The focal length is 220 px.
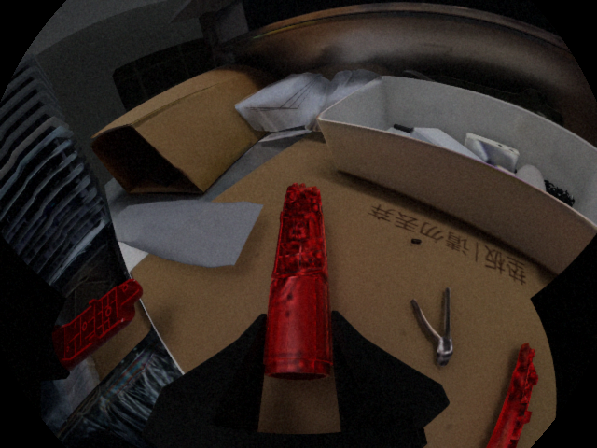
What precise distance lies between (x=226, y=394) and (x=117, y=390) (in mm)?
281

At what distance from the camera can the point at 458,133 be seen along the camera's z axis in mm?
255

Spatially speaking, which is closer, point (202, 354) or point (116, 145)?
point (202, 354)

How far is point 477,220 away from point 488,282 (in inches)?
2.42

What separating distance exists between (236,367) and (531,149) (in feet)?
1.276

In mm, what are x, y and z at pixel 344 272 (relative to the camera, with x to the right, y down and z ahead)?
(37, 39, 175)

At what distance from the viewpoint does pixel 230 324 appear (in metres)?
0.156

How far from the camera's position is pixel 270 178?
0.298m

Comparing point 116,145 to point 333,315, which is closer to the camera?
point 333,315

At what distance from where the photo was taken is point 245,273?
0.626 feet

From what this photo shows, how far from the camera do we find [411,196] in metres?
0.215

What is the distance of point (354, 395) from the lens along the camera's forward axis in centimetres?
7.9

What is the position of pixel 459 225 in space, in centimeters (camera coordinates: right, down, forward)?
(16.2, 0.1, 18.3)

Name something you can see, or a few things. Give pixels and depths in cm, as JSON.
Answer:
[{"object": "brown cardboard box", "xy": [164, 136], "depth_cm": 28.1}, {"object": "white packaging", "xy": [282, 91], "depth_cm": 38.5}, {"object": "flat tapered sleeve", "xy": [216, 237], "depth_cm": 18.6}]

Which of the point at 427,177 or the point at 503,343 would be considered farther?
the point at 427,177

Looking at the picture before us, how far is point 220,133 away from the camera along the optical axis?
35.9 cm

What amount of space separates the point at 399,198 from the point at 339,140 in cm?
9.3

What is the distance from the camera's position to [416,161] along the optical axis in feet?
0.584
